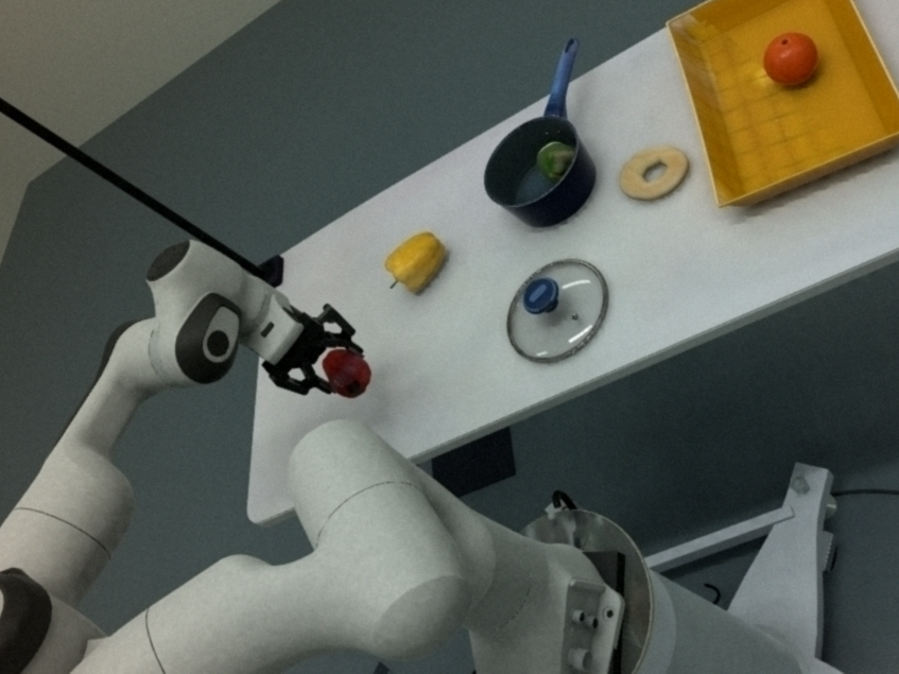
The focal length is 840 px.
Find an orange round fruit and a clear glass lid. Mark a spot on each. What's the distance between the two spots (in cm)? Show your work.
Orange round fruit: at (781, 57), depth: about 116.1 cm
Clear glass lid: at (570, 322), depth: about 119.8 cm
Gap in the image plane: about 46.9 cm
Depth gap = 119.8 - 116.1 = 3.7 cm
Total distance = sqrt(gap in the image plane^2 + depth gap^2) = sqrt(46.9^2 + 3.7^2) = 47.0 cm
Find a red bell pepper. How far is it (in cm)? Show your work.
Position in the image: (356, 379)
Opposite edges: (322, 361), (367, 385)
Size in pixels = sqrt((367 - 322)^2 + (385 - 361)^2) = 51 px
Real size: about 8.1 cm
Distance from the camera = focal length * real size / size in pixels = 840 * 8.1 / 51 = 133.4 cm
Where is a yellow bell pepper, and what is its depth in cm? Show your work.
Position in the image: (420, 259)
Opposite edges: (389, 287), (438, 238)
Size in pixels = sqrt((438 - 389)^2 + (287 - 238)^2) = 69 px
Real size: about 11.6 cm
Distance from the camera = focal length * real size / size in pixels = 840 * 11.6 / 69 = 141.2 cm
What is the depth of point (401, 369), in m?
1.37
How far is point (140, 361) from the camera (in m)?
1.03
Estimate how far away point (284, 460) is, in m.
1.42
